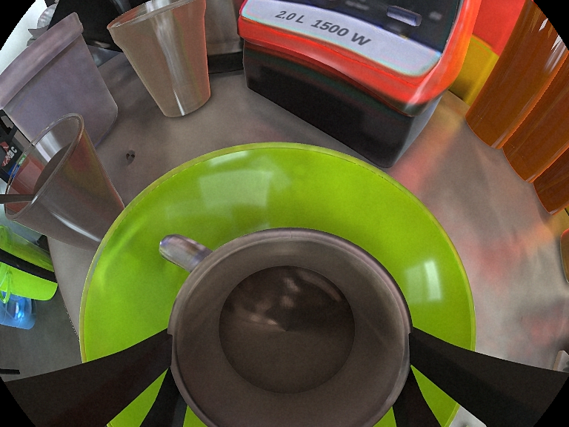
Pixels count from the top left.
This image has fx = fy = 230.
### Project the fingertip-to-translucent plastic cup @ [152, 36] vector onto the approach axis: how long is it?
Approximately 8.1 cm

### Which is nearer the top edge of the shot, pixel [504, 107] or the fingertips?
Pixel [504, 107]

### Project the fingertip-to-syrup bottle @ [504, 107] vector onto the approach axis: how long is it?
Approximately 10.7 cm

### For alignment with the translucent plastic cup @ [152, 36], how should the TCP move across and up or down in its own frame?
Left: 9.9 cm, up: 16.0 cm

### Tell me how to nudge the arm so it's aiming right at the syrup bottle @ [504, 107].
Right: 23.7 cm, up: 13.7 cm

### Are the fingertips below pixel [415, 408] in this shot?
No

